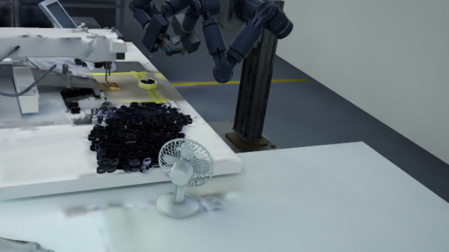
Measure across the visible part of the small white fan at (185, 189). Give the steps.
Actual size ≈ 25.1 cm
Edge pixels: (184, 218), (187, 138)
Size in pixels = sqrt((187 - 184)^2 + (218 - 138)^2) = 80 px
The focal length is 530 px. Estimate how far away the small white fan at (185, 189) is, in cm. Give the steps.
Distance = focal length * actual size / size in pixels = 530 * 25.1 / 80 = 166.3 cm
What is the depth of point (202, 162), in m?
1.700
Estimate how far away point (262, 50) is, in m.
2.644
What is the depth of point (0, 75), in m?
2.330
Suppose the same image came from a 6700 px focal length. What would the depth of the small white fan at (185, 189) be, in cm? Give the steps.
Distance = focal length * actual size / size in pixels = 6700 * 25.1 / 80 = 2102.1 cm
